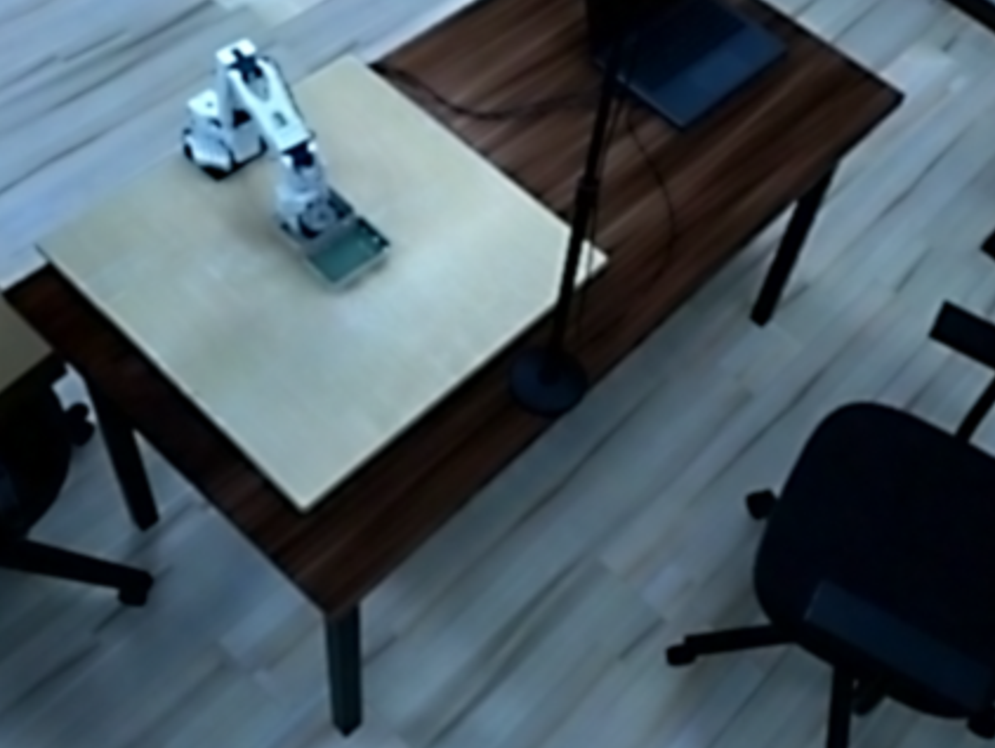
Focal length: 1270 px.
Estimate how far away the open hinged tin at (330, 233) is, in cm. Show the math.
Physical span ≈ 11.6 cm
Edges: (303, 261), (355, 209)
Span in the image = √((355 - 303)² + (261 - 209)²) = 74 px
Distance from the camera = focal length × physical span / span in the image = 1270 × 11.6 / 74 = 199.1 cm
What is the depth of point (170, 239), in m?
1.898
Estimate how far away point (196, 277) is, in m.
1.865
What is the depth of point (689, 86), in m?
2.274
